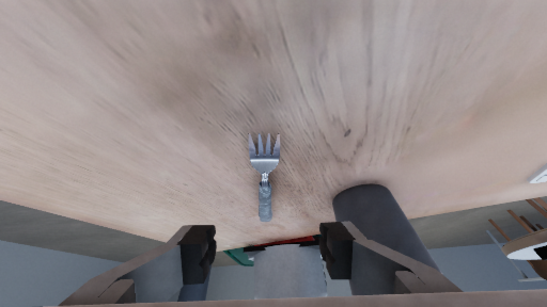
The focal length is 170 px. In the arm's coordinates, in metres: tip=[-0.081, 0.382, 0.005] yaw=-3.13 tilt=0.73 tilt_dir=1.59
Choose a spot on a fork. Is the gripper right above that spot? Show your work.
Fork: at (265, 160)
Where the gripper would land: (266, 146)
Gap right in the picture ≈ -0.001 m
Gap up in the picture ≈ -0.023 m
Picture right, in the arm's axes = (cos(yaw), sin(yaw)) = (cos(-3.13), sin(-3.13)) = (-1.000, -0.012)
Picture up, in the arm's axes = (-sin(yaw), cos(yaw)) = (0.012, -1.000)
Move = gap right · picture right + gap up · picture up = -0.001 · (-1.000, -0.012) + (-0.023) · (0.012, -1.000) = (0.001, 0.023) m
Goal = tip + move = (-0.081, 0.382) + (0.001, 0.023) = (-0.080, 0.405) m
Distance to move = √(0.001² + 0.023²) = 0.023 m
Lined up (within 0.02 m)? 0.023 ≥ 0.02, so no
